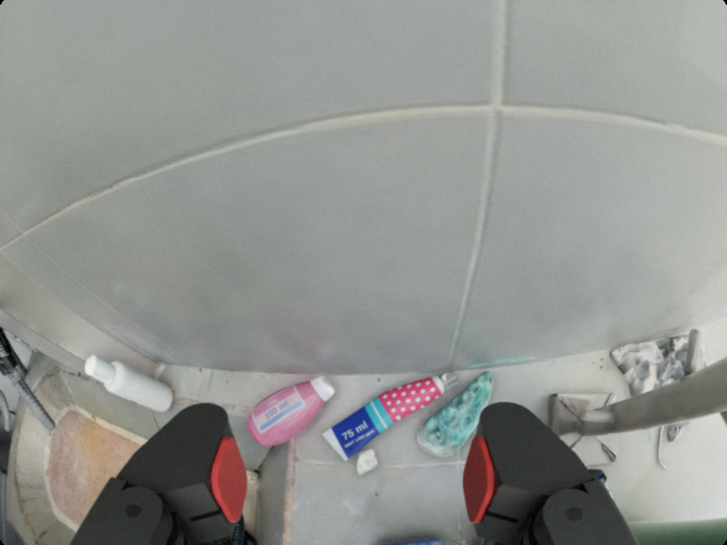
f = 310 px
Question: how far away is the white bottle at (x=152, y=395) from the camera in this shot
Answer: 35.1 centimetres

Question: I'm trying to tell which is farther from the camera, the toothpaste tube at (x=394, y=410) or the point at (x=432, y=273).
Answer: the toothpaste tube at (x=394, y=410)

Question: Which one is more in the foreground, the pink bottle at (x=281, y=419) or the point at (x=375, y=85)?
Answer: the point at (x=375, y=85)

